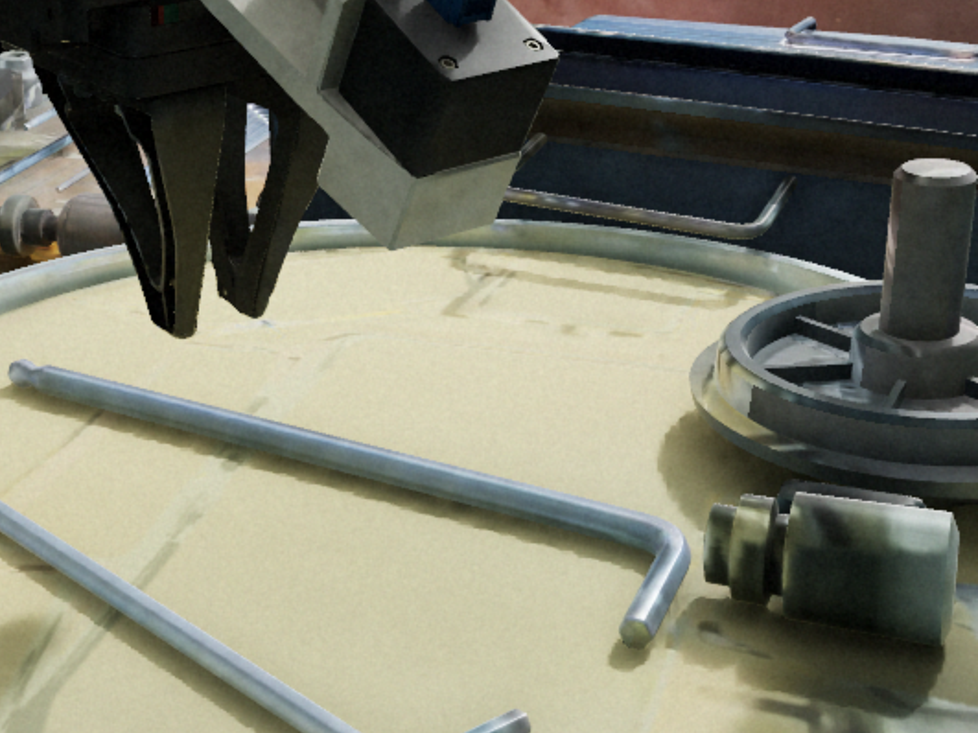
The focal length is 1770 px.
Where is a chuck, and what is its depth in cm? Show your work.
Pixel: (866, 551)
Endpoints: (703, 547), (955, 580)
Size in pixels = √((955 − 703)² + (580 − 547)²) = 254 px
Physical size ≈ 5.8 cm
Depth = focal length × physical size ÷ size in pixels = 1770 × 5.8 ÷ 254 = 40.4 cm
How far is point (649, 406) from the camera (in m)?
0.55
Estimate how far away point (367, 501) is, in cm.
49.8
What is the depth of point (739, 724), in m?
0.40
